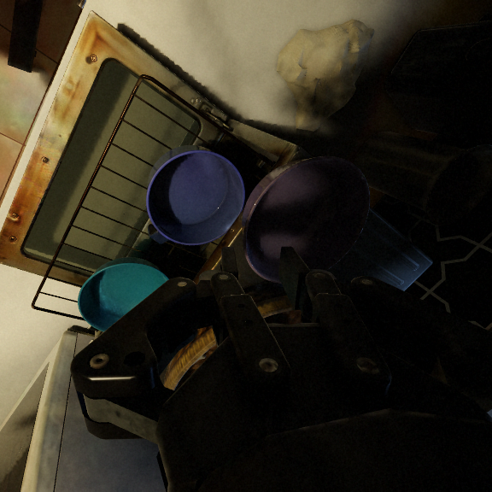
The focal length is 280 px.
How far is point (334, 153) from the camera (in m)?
0.55
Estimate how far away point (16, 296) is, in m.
0.51
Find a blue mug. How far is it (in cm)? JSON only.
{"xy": [213, 200], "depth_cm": 35.4}
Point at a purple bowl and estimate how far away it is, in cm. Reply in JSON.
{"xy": [332, 188], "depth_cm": 25.8}
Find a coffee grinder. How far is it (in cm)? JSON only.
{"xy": [490, 97], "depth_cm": 37.3}
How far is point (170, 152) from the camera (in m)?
0.30
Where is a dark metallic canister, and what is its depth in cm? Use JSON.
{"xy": [438, 166], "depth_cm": 42.5}
